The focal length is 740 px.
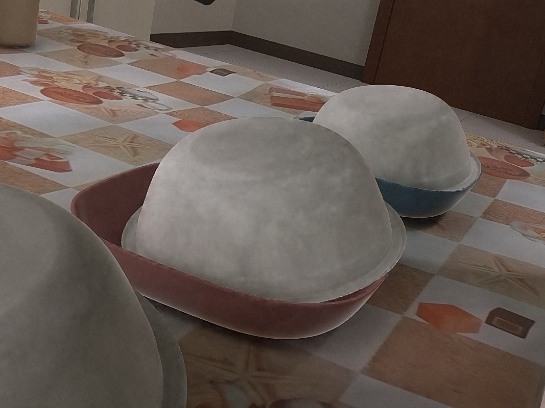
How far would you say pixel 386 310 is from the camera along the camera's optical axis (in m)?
0.352

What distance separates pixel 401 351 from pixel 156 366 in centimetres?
14.6

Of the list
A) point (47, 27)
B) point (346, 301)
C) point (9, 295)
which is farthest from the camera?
point (47, 27)

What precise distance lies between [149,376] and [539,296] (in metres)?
0.271

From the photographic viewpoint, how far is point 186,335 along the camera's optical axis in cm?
29.5

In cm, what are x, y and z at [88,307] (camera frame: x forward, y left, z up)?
(17.3, 4.3, -2.4)

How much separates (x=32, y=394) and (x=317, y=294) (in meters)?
0.167

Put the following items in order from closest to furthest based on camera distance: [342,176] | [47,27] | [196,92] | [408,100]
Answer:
[342,176] < [408,100] < [196,92] < [47,27]

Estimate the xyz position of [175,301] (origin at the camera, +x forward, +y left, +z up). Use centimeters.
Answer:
(29.4, 3.8, -3.9)

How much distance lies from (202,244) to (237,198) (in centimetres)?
2.4

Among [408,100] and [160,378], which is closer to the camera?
[160,378]

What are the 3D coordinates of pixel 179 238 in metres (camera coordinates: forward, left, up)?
(0.311, 0.039, -0.015)

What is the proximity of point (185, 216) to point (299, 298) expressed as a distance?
0.059 meters

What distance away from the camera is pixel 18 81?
2.031 feet

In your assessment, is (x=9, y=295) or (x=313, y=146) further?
(x=313, y=146)

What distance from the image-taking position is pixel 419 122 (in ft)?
1.584

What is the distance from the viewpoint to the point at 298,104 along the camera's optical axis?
728 mm

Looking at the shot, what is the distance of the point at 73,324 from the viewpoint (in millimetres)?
167

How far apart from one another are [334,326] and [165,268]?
73 mm

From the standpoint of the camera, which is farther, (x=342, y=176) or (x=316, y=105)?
(x=316, y=105)

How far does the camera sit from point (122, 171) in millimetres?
464

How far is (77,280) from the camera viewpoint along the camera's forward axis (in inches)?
6.90

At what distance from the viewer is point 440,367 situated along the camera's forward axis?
30.7cm
